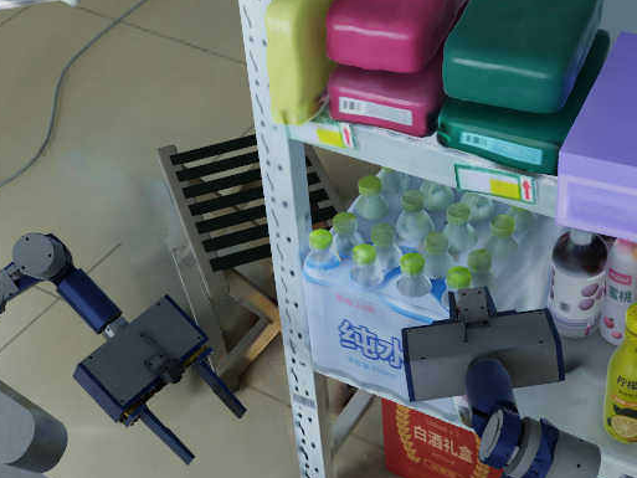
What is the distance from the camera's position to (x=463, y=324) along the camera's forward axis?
4.107 feet

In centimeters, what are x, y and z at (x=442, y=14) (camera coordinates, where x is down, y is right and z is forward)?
(-25.4, 14.0, 140.5)

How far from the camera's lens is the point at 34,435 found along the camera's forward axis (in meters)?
0.921

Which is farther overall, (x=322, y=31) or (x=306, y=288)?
(x=306, y=288)

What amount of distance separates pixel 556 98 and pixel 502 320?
243 millimetres

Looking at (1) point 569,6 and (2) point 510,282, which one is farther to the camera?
(2) point 510,282

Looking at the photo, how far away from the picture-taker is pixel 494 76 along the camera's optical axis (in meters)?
1.311

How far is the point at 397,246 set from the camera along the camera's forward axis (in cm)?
163.5

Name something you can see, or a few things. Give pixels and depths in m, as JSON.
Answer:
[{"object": "wooden folding stool", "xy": [216, 283], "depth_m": 1.971}, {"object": "dark green package", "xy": [520, 27], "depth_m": 1.339}, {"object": "pink pack", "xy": [374, 16], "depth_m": 1.366}]

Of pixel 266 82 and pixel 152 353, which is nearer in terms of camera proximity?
pixel 266 82

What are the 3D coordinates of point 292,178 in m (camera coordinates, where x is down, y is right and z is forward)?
(-0.075, -0.032, 1.556)

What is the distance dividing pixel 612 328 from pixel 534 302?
0.113 m

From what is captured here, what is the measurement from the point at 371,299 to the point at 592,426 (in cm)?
33.9

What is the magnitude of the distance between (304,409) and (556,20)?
2.514ft

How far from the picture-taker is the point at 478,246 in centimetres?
161.8

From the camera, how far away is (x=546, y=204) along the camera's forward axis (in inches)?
53.42

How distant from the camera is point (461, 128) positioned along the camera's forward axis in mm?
1358

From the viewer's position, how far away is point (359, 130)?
56.65 inches
